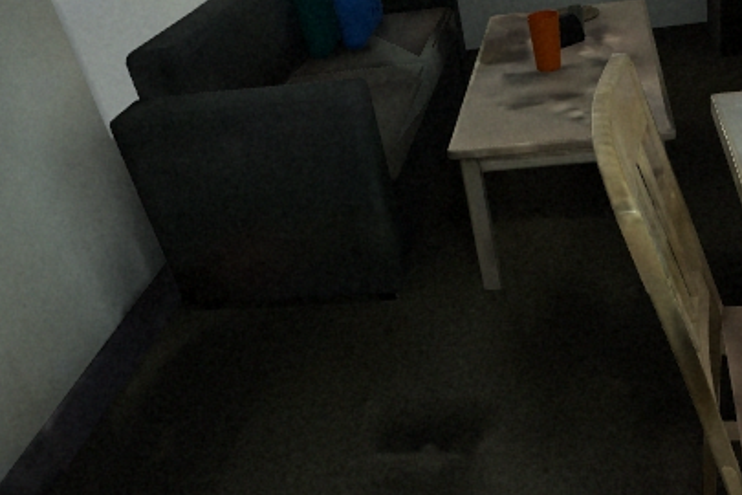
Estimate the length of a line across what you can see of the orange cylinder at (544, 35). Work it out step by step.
Real span ≈ 17.6 cm
Edge pixels: (542, 11), (547, 71)
Span in the image = sqrt((547 - 542)^2 + (71 - 11)^2) = 60 px
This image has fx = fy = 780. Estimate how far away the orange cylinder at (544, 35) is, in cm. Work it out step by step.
Depth = focal length * real span / span in the image = 780 * 17.6 / 60 = 228.8 cm
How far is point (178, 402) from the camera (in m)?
1.948
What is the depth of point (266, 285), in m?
2.154
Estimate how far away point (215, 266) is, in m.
2.142
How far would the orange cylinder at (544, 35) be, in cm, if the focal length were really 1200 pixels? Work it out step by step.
Depth = focal length * real span / span in the image = 1200 * 17.6 / 60 = 352.0 cm
